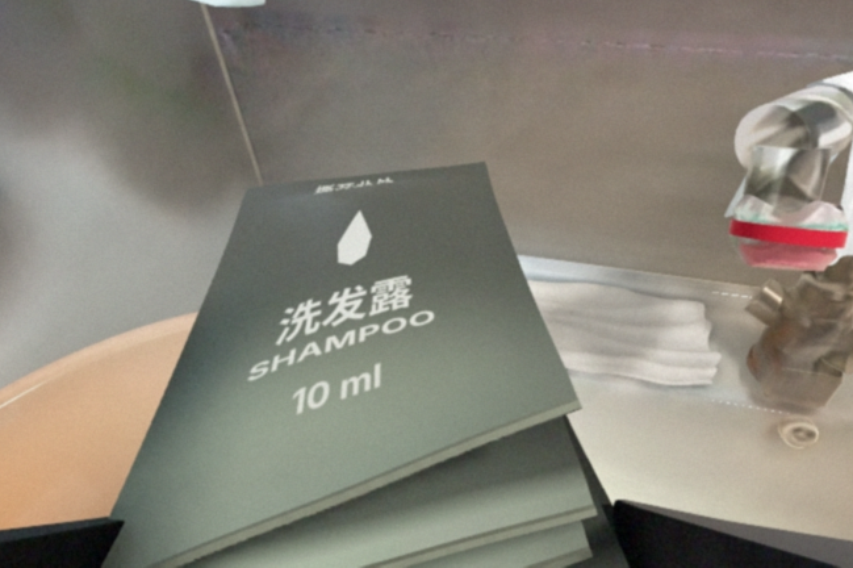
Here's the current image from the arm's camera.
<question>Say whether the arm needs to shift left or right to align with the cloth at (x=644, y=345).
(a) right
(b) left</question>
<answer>(a)</answer>
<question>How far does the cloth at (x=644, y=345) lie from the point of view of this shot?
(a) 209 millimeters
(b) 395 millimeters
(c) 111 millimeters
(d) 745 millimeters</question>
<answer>(b)</answer>
